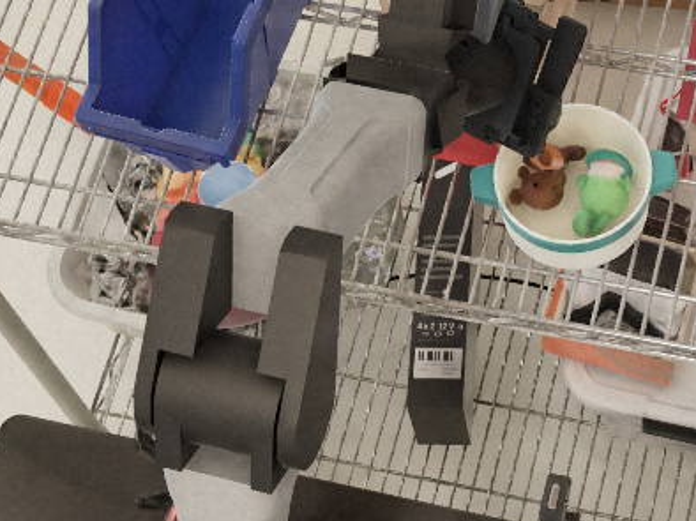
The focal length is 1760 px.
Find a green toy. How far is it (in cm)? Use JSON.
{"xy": [608, 184], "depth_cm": 141.2}
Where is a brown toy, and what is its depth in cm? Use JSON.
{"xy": [539, 182], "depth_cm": 142.4}
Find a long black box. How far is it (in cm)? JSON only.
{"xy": [447, 377], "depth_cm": 191.1}
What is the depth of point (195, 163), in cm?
147.7
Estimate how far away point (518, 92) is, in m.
1.22
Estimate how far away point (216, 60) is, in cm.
153.5
